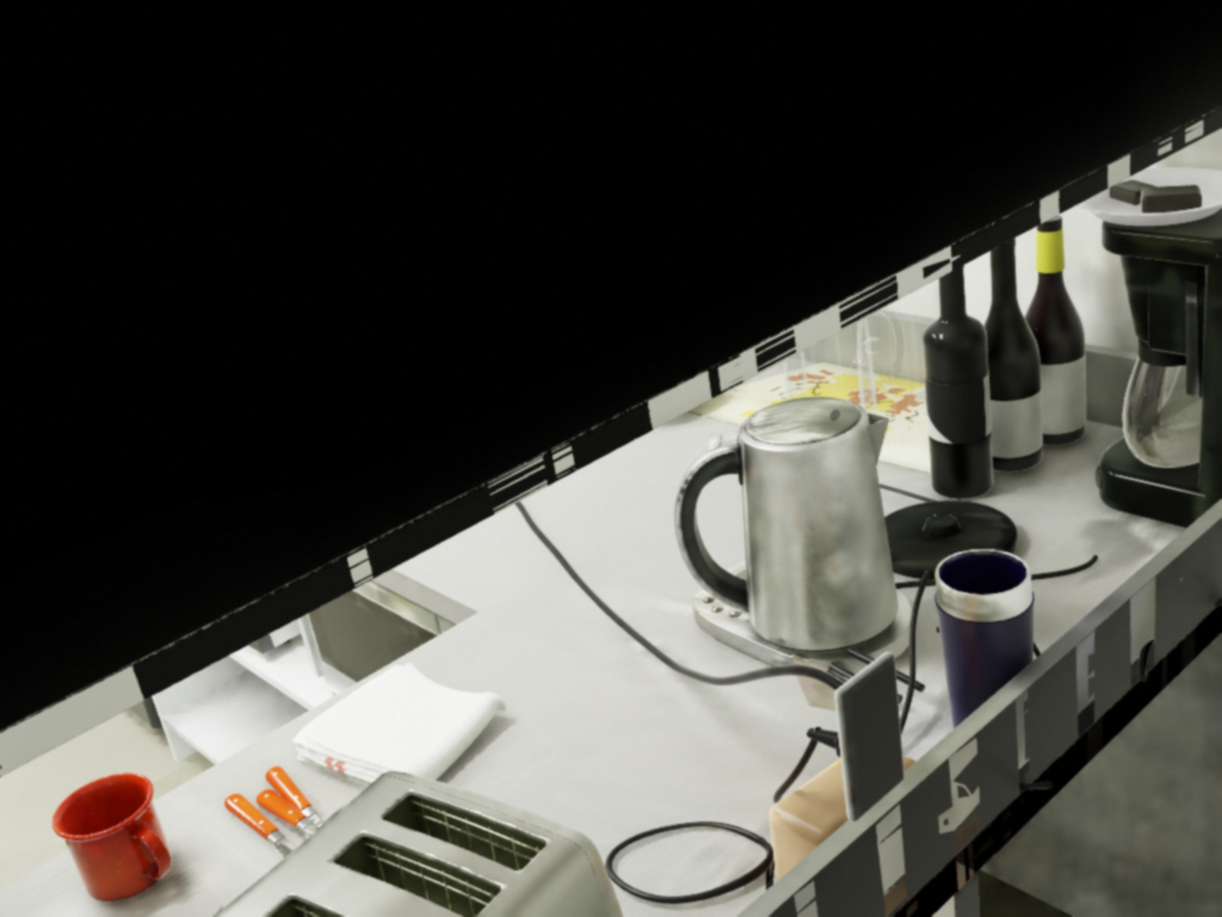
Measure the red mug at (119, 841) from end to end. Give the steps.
Physical span ≈ 11.5 cm
Endpoints: (90, 782), (144, 890)
Apparent span = √((144 - 90)² + (890 - 782)²) = 121 px
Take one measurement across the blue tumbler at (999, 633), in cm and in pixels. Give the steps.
Physical span ≈ 7.9 cm
Endpoints: (940, 642), (1033, 628)
Apparent span = √((1033 - 940)² + (642 - 628)²) = 94 px
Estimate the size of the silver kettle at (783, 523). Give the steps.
Physical span ≈ 24.9 cm
Endpoints: (778, 403), (790, 649)
Apparent span = √((790 - 778)² + (649 - 403)²) = 246 px
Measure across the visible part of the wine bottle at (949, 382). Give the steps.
Physical span ≈ 7.4 cm
Endpoints: (925, 384), (989, 380)
Apparent span = √((989 - 925)² + (384 - 380)²) = 64 px
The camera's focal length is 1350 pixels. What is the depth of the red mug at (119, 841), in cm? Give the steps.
Distance from the camera = focal length · physical span / apparent span = 1350 · 11.5 / 121 = 128.3 cm
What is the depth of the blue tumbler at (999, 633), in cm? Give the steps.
Distance from the camera = focal length · physical span / apparent span = 1350 · 7.9 / 94 = 113.5 cm
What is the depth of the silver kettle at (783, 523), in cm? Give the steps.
Distance from the camera = focal length · physical span / apparent span = 1350 · 24.9 / 246 = 136.6 cm
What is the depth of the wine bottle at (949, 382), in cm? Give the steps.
Distance from the camera = focal length · physical span / apparent span = 1350 · 7.4 / 64 = 156.1 cm
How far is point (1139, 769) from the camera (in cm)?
200.6
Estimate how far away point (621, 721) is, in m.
1.361
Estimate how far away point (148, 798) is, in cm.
123.2
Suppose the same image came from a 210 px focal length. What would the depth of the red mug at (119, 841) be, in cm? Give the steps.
Distance from the camera = focal length · physical span / apparent span = 210 · 11.5 / 121 = 20.0 cm
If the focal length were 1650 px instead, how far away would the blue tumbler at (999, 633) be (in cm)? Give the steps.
Distance from the camera = focal length · physical span / apparent span = 1650 · 7.9 / 94 = 138.7 cm
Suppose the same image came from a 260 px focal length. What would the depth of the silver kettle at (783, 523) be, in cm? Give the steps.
Distance from the camera = focal length · physical span / apparent span = 260 · 24.9 / 246 = 26.3 cm
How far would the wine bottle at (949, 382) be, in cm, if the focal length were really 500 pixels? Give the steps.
Distance from the camera = focal length · physical span / apparent span = 500 · 7.4 / 64 = 57.8 cm
